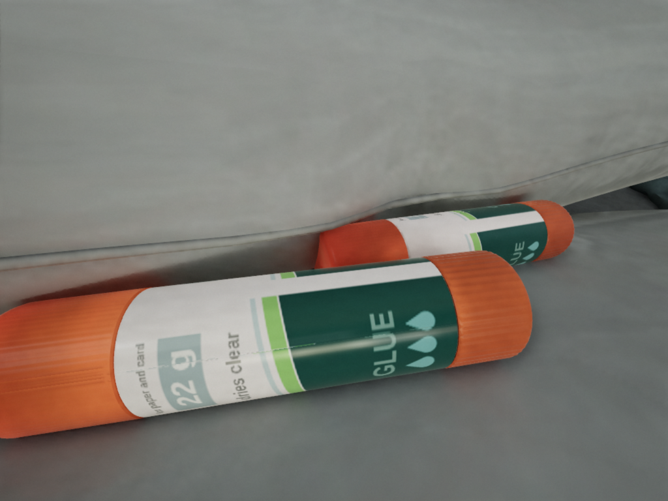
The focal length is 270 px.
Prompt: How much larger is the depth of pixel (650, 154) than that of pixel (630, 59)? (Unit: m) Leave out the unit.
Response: 0.023

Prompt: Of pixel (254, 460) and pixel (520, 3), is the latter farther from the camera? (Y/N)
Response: Y

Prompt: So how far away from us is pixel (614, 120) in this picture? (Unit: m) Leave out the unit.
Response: 0.120

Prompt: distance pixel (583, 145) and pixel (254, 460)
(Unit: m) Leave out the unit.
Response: 0.165

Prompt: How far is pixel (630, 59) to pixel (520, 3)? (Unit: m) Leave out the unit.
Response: 0.055

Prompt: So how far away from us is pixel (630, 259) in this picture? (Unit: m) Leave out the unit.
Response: 0.124

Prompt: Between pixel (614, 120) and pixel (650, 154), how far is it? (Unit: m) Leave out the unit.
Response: 0.049

